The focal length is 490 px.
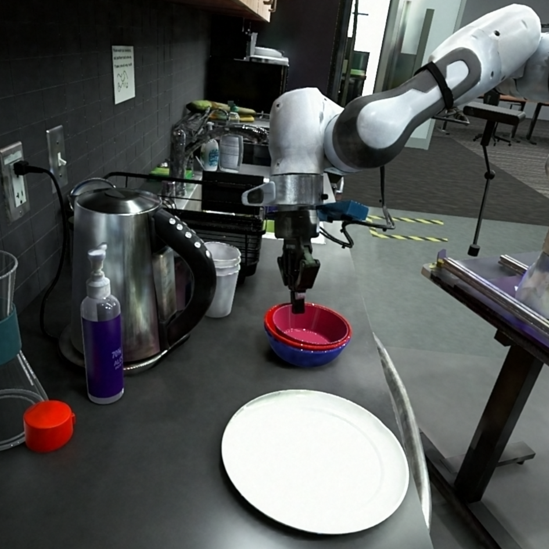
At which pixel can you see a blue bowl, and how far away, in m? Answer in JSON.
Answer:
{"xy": [330, 355], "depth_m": 0.739}

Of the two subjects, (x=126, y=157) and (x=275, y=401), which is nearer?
(x=275, y=401)

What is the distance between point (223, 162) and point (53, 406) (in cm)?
130.6

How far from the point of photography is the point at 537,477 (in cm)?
174.2

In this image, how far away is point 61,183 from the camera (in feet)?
2.99

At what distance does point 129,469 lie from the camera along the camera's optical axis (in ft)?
1.78

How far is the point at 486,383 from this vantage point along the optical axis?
87.54 inches

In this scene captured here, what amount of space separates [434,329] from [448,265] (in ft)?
4.33

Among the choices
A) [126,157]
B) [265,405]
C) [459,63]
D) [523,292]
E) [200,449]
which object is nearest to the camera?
[200,449]

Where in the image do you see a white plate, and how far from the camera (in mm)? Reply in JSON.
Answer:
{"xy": [336, 459], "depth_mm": 586}

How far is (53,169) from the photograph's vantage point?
87.3cm

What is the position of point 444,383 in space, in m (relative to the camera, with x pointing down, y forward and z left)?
(0.494, 2.186, -0.762)

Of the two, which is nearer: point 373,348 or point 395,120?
point 395,120

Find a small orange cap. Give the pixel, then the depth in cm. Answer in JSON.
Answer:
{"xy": [50, 429], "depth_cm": 54.1}

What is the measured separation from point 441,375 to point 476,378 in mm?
161

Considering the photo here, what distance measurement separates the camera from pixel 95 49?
1.03 m

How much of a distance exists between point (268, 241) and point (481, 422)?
2.839 feet

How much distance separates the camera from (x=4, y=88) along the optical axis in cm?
70.0

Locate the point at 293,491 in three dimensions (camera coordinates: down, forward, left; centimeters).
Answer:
(24.5, 53.6, -2.1)

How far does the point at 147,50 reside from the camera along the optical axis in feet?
4.72
